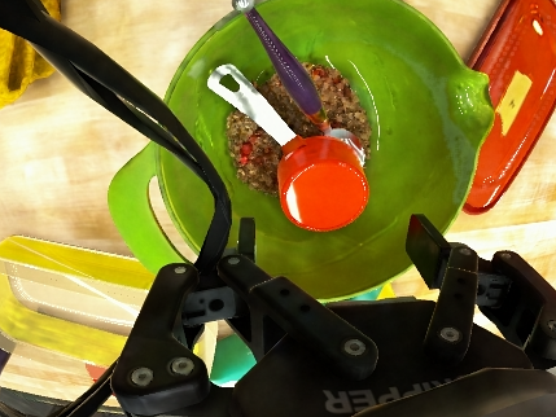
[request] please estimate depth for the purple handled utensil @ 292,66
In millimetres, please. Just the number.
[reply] 160
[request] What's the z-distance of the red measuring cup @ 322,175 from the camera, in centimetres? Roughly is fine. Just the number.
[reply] 21
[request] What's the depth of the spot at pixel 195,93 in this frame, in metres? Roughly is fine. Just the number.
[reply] 0.19
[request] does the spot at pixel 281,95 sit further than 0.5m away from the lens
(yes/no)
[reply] no
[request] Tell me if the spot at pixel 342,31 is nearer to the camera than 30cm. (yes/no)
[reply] yes
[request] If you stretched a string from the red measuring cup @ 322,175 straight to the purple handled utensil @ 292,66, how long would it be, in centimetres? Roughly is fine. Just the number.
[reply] 7
